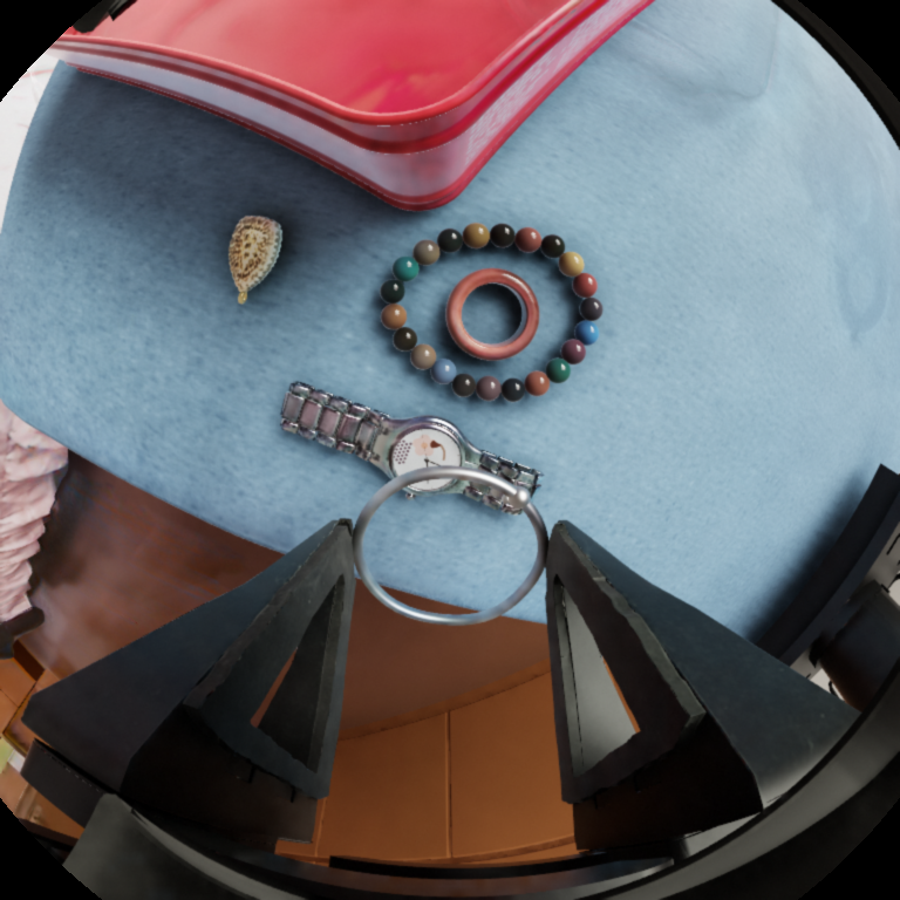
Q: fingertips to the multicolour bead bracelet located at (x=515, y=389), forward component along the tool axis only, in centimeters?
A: Something like 4.4cm.
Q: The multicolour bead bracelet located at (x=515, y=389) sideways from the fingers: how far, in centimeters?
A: 2.0cm right or so.
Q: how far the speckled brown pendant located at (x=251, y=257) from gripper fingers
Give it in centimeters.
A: Close to 10.7cm.
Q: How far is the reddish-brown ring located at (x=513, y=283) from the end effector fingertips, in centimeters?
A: Around 7.7cm, I'd say.
